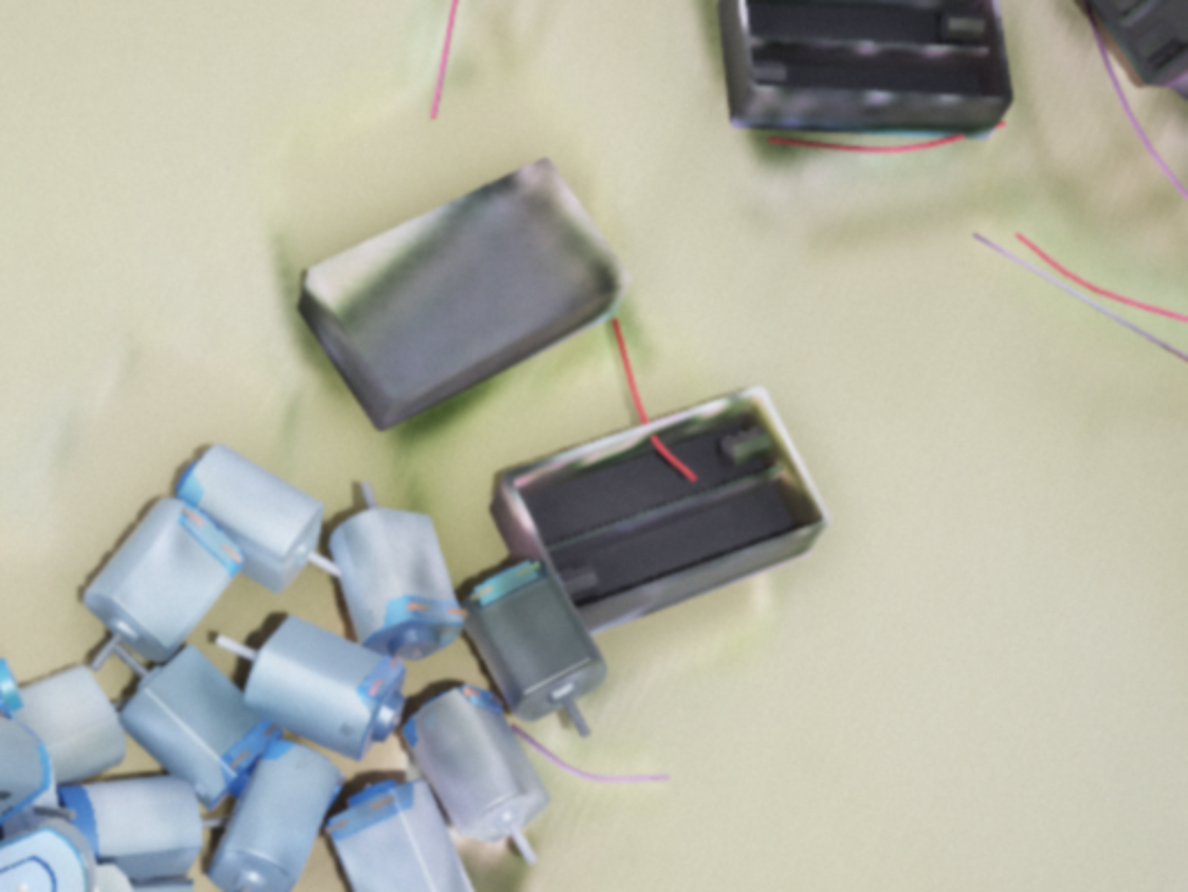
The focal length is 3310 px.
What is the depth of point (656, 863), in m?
0.622
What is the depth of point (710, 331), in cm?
67.6
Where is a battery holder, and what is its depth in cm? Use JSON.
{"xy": [432, 338], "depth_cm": 64.5}
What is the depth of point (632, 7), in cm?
70.7
